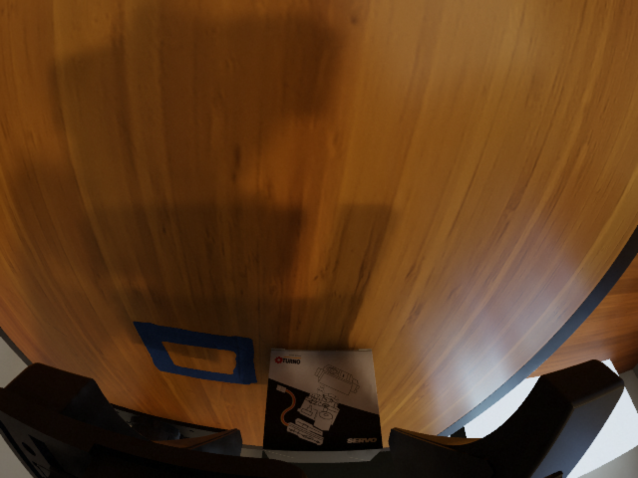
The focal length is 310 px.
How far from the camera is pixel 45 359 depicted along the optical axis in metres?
0.221

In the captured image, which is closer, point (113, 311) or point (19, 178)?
point (19, 178)

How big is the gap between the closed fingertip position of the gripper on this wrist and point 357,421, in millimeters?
23

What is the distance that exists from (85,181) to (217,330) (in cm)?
10.4

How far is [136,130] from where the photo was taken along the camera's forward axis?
0.091m

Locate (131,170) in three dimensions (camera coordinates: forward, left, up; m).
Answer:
(0.101, 0.071, 0.026)

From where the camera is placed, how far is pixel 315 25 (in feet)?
0.242

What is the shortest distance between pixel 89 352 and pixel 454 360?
28.2 cm

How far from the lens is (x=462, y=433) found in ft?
3.457

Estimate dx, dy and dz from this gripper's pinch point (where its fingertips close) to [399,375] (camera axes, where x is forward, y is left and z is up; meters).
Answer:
(0.067, -0.058, 0.002)

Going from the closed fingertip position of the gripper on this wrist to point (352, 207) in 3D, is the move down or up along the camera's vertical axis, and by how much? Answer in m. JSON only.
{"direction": "up", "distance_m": 0.111}

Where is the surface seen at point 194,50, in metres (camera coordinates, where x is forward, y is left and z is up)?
(0.076, 0.037, 0.057)

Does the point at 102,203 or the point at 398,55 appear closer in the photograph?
the point at 398,55

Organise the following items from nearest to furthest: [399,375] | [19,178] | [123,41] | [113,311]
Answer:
[123,41], [19,178], [113,311], [399,375]

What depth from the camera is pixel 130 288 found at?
5.57 inches

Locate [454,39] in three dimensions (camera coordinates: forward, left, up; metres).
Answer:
(0.074, -0.041, 0.060)

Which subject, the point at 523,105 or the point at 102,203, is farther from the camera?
the point at 102,203

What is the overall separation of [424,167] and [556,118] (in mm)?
59

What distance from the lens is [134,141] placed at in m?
0.093

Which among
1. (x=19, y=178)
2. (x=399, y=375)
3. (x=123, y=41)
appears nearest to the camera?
(x=123, y=41)

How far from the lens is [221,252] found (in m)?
0.126

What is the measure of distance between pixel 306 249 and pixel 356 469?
4.008ft

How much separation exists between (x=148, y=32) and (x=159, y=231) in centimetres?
7.9

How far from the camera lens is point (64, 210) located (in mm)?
110

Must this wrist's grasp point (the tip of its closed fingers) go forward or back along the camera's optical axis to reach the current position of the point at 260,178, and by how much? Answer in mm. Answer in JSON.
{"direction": "back", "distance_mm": 28}

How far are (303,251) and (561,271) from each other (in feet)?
0.477

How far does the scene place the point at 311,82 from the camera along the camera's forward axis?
0.277ft
